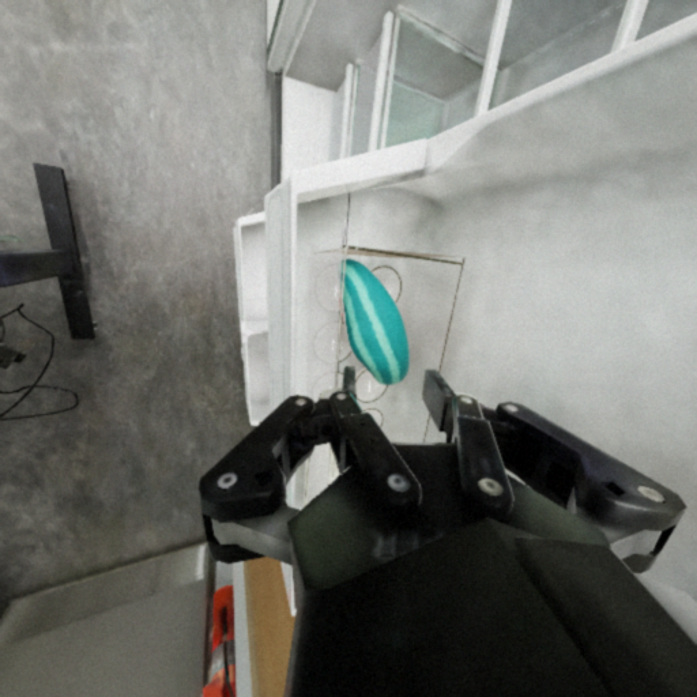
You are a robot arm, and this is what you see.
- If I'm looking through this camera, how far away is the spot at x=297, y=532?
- approximately 6.7 cm
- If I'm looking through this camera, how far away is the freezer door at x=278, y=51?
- approximately 89.6 cm
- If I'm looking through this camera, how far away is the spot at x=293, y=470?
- approximately 11.2 cm
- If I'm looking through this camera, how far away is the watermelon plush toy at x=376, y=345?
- approximately 20.9 cm
